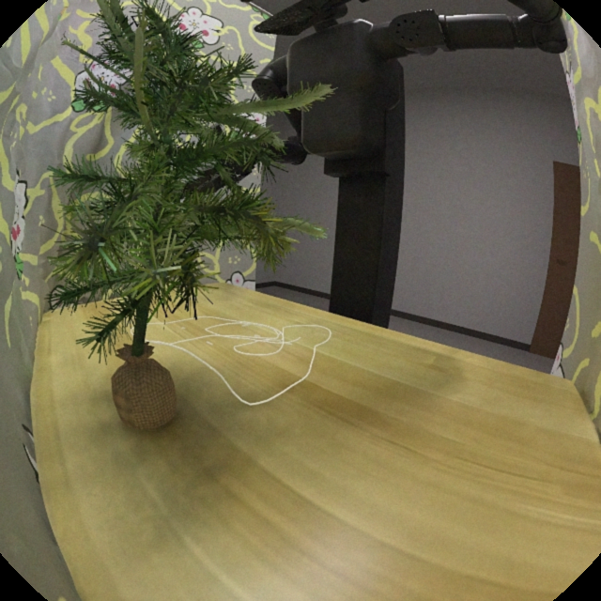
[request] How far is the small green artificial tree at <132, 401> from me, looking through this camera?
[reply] 19.6 cm
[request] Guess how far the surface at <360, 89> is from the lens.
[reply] 46.4 cm
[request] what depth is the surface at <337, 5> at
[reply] 17.3 cm
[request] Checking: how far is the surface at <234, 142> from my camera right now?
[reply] 17.7 cm
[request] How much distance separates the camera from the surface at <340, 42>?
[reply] 41.6 cm
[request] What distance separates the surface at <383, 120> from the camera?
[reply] 56.4 cm
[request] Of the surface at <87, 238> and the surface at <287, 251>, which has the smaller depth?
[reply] The surface at <87, 238>
